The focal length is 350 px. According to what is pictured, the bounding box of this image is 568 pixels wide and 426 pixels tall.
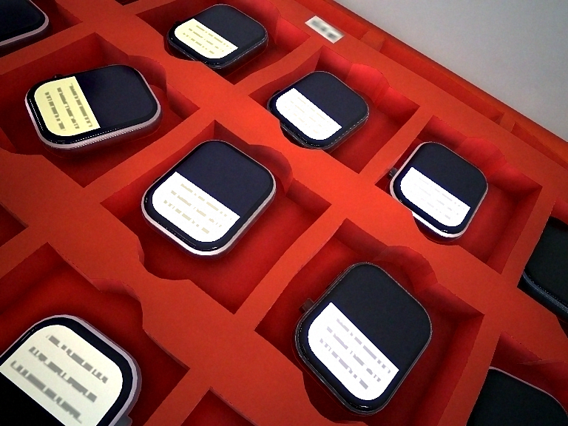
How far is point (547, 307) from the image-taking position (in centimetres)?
16.1

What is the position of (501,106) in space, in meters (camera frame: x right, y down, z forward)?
(0.152, -0.075, 0.247)

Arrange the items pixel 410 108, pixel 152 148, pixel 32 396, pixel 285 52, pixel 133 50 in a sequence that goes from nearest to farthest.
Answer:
pixel 32 396 → pixel 152 148 → pixel 133 50 → pixel 410 108 → pixel 285 52

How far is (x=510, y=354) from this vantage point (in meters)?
0.14

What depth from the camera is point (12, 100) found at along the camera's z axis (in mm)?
155

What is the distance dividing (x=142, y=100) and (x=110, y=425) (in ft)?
0.42

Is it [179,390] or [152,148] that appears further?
[152,148]

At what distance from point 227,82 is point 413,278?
12.5cm

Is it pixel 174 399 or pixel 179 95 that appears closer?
pixel 174 399

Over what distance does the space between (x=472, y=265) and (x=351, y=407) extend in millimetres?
77

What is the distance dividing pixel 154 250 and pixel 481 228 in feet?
0.52

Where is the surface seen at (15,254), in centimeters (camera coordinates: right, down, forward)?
(-8.6, 1.3, 11.3)

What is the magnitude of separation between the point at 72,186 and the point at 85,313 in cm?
4.6

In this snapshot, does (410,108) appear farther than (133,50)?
Yes

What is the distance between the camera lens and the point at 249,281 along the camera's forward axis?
0.14 metres

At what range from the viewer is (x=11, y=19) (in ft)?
0.55

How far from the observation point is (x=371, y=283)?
141 millimetres

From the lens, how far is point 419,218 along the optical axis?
16.4 cm

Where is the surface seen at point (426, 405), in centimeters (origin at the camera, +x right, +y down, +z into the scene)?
(5.2, 7.1, 13.0)

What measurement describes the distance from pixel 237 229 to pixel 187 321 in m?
0.04

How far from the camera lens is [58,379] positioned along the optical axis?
0.10 m

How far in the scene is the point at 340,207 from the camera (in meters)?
0.15

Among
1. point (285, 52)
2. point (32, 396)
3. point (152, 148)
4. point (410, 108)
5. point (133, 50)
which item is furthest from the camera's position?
point (285, 52)
